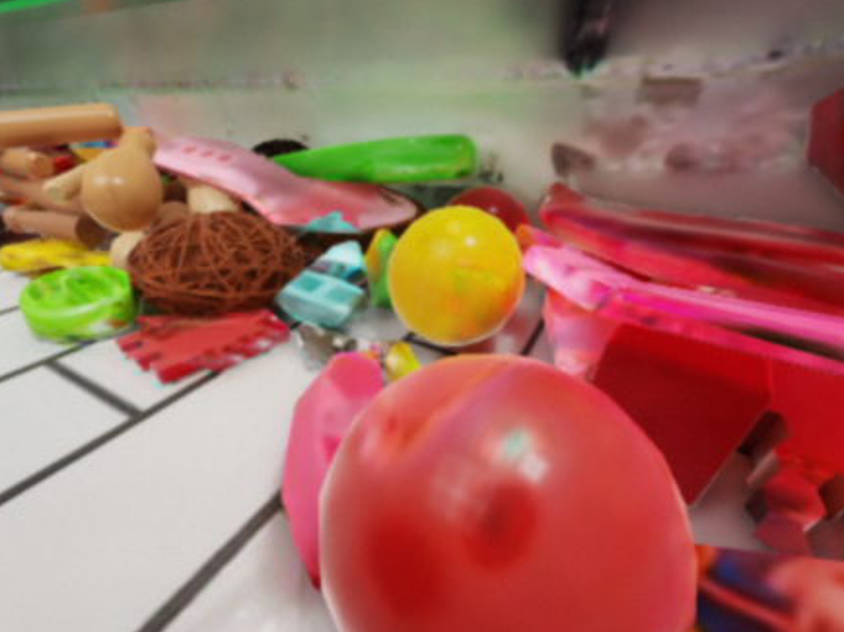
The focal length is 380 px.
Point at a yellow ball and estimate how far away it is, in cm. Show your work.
Pixel: (463, 282)
Opposite edges: (456, 206), (456, 346)
Size in the image = 346 - 206 = 140 px
True size ≈ 6.0 cm
Distance = focal length * true size / size in the image = 380 * 6.0 / 140 = 16.3 cm
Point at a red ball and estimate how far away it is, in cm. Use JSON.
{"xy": [504, 578], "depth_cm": 4.5}
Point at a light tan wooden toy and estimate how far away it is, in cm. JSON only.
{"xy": [133, 183], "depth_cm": 21.8}
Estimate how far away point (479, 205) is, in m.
0.22
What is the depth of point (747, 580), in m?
0.09
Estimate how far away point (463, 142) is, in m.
0.23
